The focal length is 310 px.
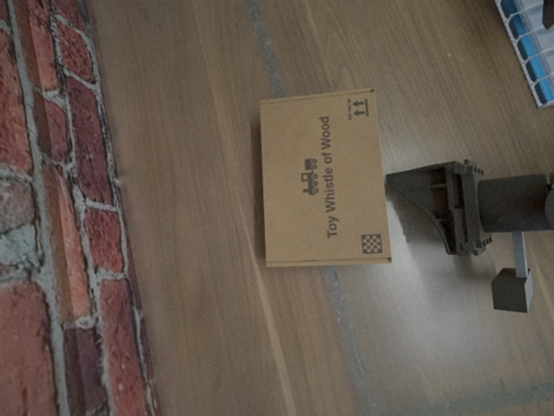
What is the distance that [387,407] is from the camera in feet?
1.283

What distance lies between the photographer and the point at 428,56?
1.448 ft

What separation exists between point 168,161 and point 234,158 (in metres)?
0.104

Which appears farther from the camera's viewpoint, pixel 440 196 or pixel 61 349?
pixel 440 196

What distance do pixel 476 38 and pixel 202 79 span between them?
1.310 feet

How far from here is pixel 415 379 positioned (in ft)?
1.282

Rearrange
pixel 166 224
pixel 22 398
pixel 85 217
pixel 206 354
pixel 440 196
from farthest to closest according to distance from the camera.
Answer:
pixel 166 224 → pixel 206 354 → pixel 85 217 → pixel 440 196 → pixel 22 398

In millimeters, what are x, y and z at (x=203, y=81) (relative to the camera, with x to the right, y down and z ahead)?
(-114, -197, 486)

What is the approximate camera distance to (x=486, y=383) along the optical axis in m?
0.379

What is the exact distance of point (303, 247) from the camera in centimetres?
36.4

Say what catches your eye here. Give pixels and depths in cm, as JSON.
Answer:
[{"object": "cardboard packing box", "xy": [318, 139], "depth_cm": 37.9}]

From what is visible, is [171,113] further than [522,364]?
Yes

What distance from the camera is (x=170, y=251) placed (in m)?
0.458

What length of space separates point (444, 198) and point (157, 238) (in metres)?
0.387

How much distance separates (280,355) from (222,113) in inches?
14.03

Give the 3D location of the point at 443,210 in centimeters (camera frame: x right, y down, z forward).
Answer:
(18.9, 0.2, 35.3)

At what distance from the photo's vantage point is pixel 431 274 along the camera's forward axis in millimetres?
404

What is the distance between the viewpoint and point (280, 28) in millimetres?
479
